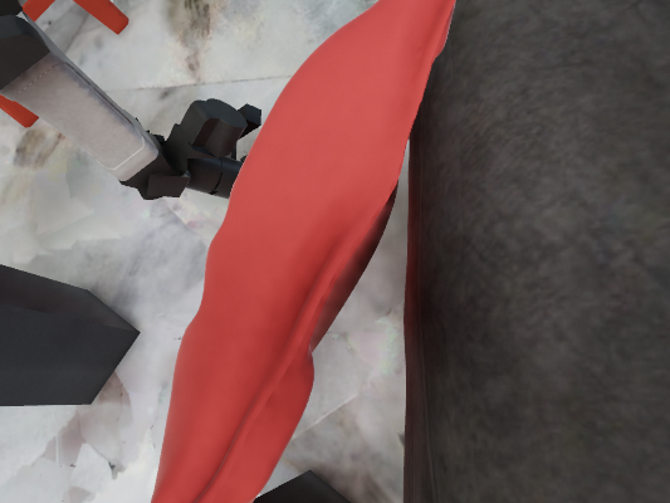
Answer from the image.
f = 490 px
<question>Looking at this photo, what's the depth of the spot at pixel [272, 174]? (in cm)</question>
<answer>26.5</answer>
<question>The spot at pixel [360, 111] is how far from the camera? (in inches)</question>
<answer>9.9</answer>
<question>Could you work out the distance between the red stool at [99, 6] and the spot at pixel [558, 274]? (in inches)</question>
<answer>41.0</answer>
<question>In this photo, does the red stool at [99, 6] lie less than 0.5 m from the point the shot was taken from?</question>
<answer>No</answer>
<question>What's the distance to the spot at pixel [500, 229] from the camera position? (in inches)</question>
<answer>11.2</answer>
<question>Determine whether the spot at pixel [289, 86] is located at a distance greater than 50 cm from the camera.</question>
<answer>No</answer>
